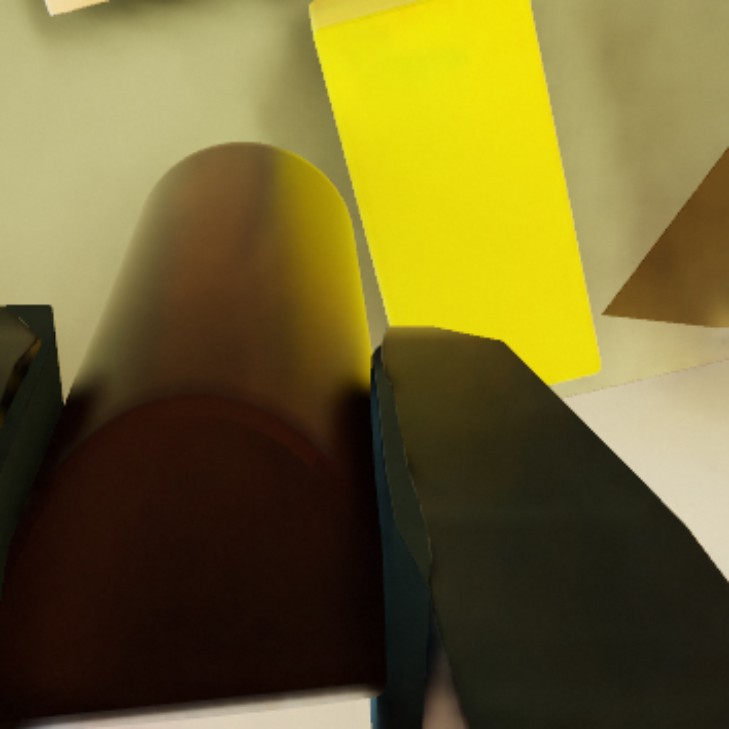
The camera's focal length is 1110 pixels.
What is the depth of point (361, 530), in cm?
6.8
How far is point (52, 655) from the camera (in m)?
0.066
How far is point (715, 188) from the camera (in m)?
0.185
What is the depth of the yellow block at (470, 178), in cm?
15.4
